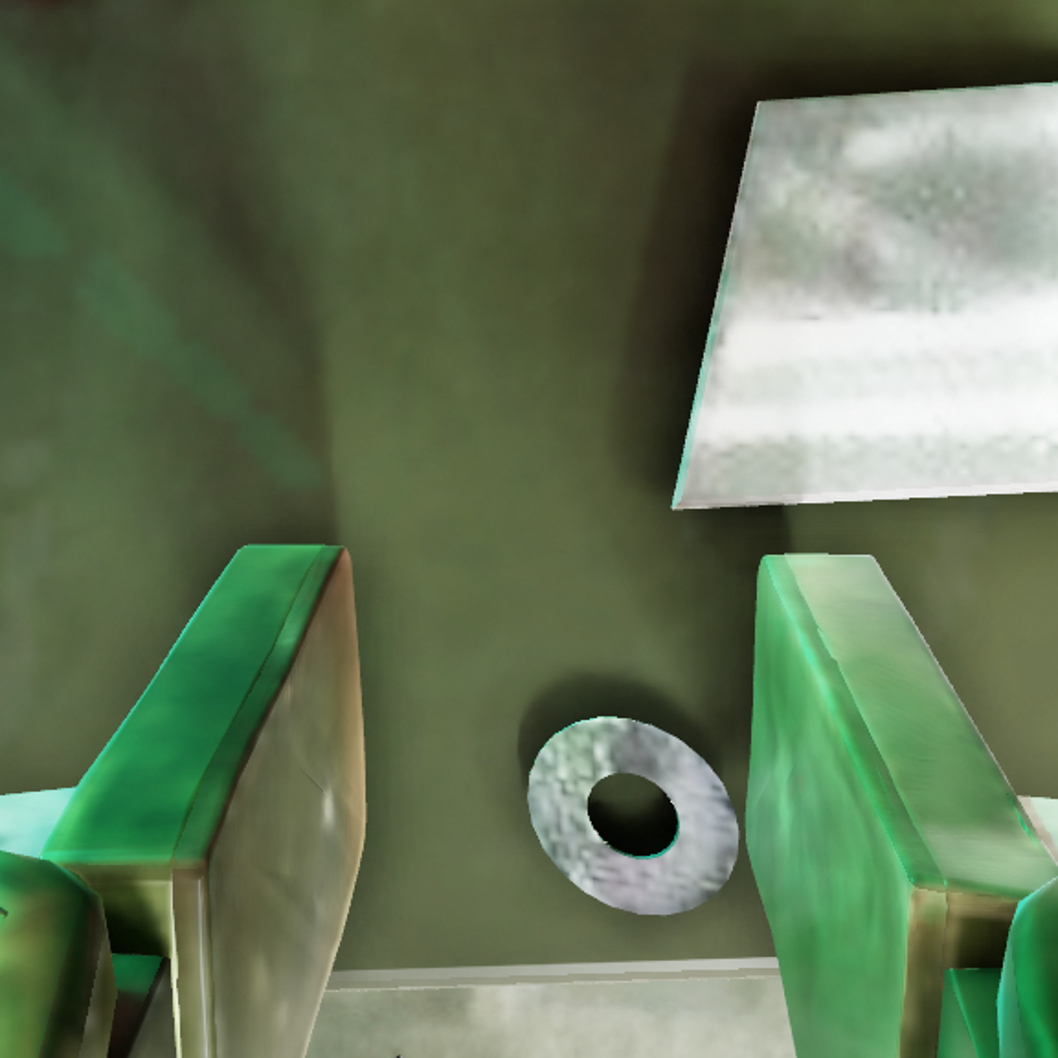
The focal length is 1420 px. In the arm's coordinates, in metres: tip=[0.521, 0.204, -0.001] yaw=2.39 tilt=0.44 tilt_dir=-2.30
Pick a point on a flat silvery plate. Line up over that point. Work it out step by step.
Flat silvery plate: pixel (880, 335)
Where the gripper would land: (556, 688)
Gap right in the picture ≈ 0.023 m
Gap up in the picture ≈ 0.024 m
Picture right, in the arm's axes = (cos(yaw), sin(yaw)) = (cos(2.39), sin(2.39)) = (-0.731, 0.683)
Picture up, in the arm's axes = (-sin(yaw), cos(yaw)) = (-0.683, -0.731)
Move = gap right × picture right + gap up × picture up = 0.023 × (-0.731, 0.683) + 0.024 × (-0.683, -0.731) = (-0.033, -0.002) m
Goal = tip + move = (0.521, 0.204) + (-0.033, -0.002) = (0.488, 0.202) m
Distance to move = √((-0.033)² + (-0.002)²) = 0.033 m
Lined up before the move (within 0.02 m)? 0.033 ≥ 0.02, so no
